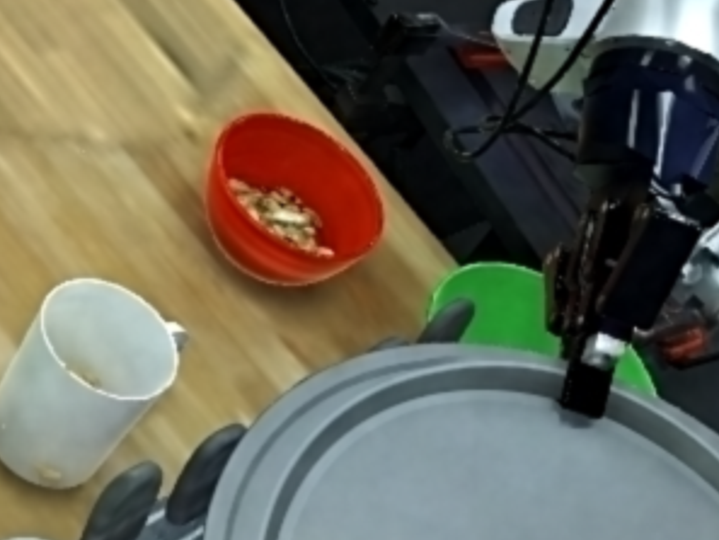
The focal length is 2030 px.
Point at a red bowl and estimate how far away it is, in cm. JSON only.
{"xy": [342, 185], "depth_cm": 120.8}
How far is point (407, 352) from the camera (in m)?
0.954
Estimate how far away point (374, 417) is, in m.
0.938
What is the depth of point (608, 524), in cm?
96.2
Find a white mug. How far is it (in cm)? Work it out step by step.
Location: (95, 313)
Opposite edges: (31, 481), (134, 293)
Span in the image = sqrt((134 - 31)^2 + (481 - 293)^2) = 214 px
Real span: about 10.6 cm
Depth = focal length * real span / span in the image = 2030 * 10.6 / 214 = 100.6 cm
